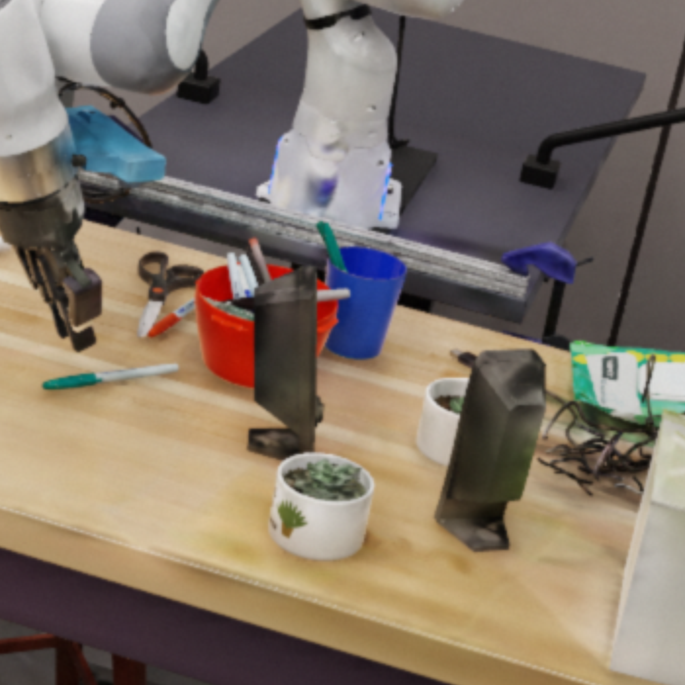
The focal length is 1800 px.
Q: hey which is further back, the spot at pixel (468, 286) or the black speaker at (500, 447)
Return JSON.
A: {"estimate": "spot at pixel (468, 286)"}
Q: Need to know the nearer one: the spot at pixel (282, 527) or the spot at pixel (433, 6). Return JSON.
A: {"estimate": "spot at pixel (282, 527)"}
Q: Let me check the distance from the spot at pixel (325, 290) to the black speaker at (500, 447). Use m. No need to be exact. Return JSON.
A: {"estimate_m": 0.3}
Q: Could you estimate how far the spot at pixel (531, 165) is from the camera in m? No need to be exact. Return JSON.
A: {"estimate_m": 2.5}
